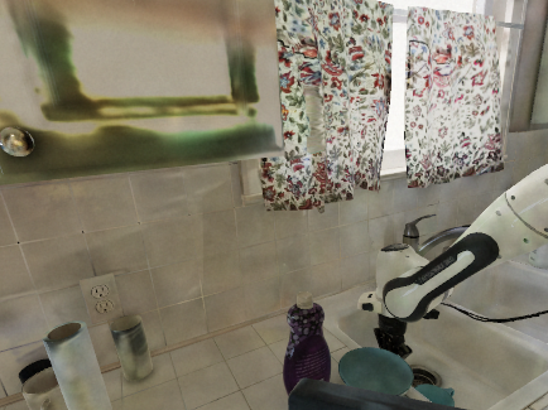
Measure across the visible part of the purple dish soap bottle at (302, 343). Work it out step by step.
Actual span ≈ 7.4 cm
Edges: (287, 343), (327, 343)
Span in the image = 327 - 287 = 40 px
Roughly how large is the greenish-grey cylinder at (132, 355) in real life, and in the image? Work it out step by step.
Actual span ≈ 14.7 cm
Edges: (124, 316), (138, 379)
Span in the image = sqrt((138 - 124)^2 + (379 - 316)^2) = 65 px
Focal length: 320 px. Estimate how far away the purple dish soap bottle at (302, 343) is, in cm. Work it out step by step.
Depth = focal length * actual span / span in the image = 320 * 7.4 / 40 = 59.2 cm
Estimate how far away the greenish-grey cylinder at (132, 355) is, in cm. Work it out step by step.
Depth = focal length * actual span / span in the image = 320 * 14.7 / 65 = 72.4 cm
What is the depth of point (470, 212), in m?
1.278
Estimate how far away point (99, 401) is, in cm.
48.9
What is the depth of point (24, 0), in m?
0.342
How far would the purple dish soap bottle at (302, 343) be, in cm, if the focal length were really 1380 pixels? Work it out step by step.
Depth = focal length * actual span / span in the image = 1380 * 7.4 / 40 = 255.3 cm
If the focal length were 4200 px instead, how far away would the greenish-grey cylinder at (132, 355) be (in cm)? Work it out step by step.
Depth = focal length * actual span / span in the image = 4200 * 14.7 / 65 = 949.8 cm
